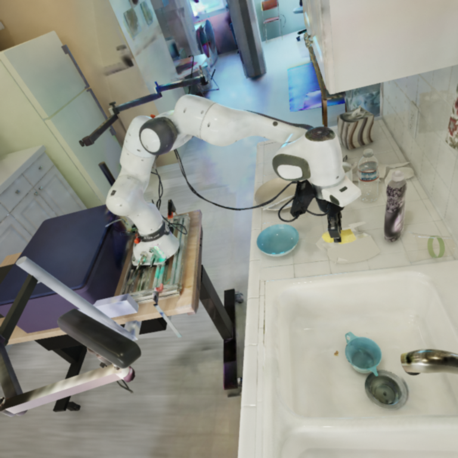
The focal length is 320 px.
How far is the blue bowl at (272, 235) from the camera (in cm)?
111.6
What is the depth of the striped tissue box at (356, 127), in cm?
137.5
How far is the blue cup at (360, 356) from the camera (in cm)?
91.4
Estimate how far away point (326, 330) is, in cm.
105.2
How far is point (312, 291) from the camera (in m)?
0.986
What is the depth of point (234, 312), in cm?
196.1
